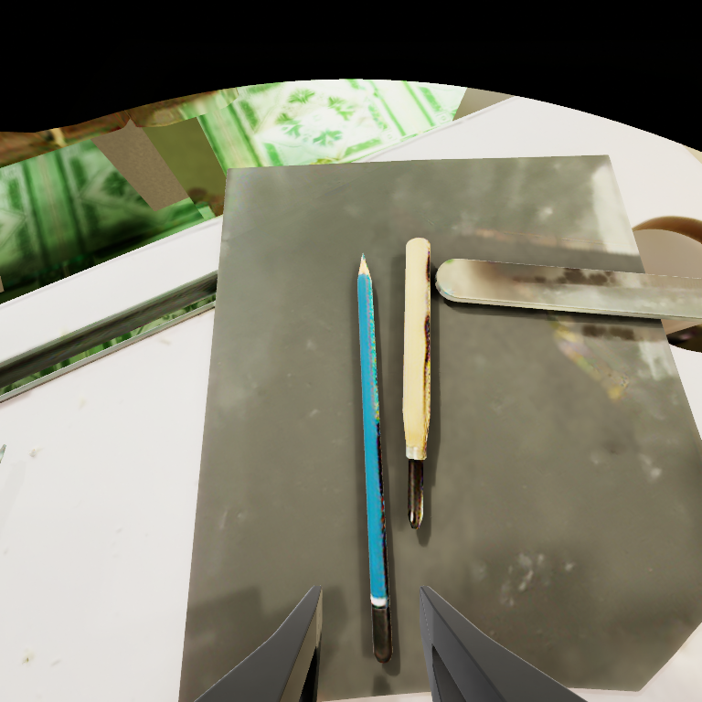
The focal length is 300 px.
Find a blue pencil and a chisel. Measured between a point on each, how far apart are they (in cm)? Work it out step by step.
Blue pencil: at (373, 472), depth ≈ 13.1 cm
Chisel: at (417, 336), depth ≈ 14.2 cm
Offset across the image ≈ 6.3 cm
Depth offset = 14.2 - 13.1 = 1.1 cm
Total distance = sqrt(offset across the image^2 + depth offset^2) = sqrt(6.3^2 + 1.1^2) = 6.4 cm
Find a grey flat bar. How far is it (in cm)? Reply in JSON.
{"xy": [496, 287], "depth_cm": 15.8}
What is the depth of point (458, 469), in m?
0.139
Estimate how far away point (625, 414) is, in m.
0.145
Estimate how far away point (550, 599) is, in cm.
12.5
